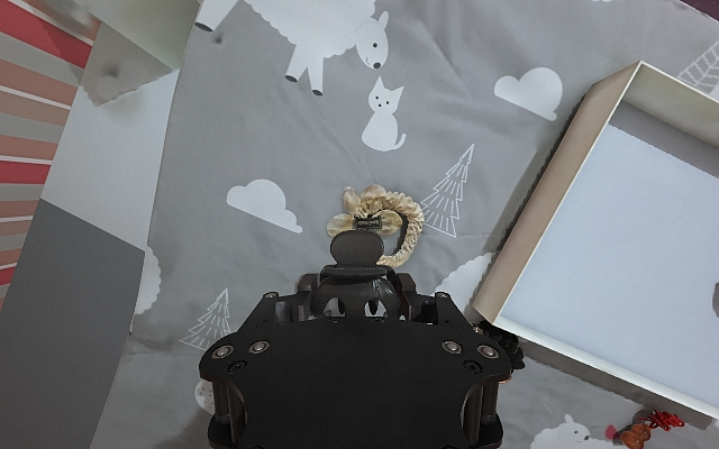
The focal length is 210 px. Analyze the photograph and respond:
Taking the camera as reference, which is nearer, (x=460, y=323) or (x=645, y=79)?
(x=460, y=323)

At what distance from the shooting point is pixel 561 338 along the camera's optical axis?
233mm

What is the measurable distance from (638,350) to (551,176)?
227 millimetres

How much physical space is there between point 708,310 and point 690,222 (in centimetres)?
10.3

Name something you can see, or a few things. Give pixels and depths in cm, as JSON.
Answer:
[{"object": "orange gourd pendant", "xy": [634, 437], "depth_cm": 24.5}]

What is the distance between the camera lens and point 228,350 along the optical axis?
0.215ft

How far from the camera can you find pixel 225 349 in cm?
6.5

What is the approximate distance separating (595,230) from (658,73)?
0.435 feet

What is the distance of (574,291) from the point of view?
22.5 cm

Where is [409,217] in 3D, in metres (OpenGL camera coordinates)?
(0.047, 0.007, -0.203)

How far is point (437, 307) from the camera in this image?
0.315 feet

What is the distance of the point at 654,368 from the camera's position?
0.239m

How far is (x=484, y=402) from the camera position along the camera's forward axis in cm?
6.4

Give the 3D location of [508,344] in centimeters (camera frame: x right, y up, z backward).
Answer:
(14.7, -11.8, -21.3)

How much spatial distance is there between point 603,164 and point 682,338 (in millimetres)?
218

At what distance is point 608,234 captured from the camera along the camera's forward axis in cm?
21.6

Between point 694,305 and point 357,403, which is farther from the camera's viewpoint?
point 694,305

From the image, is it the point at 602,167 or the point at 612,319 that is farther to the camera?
the point at 612,319
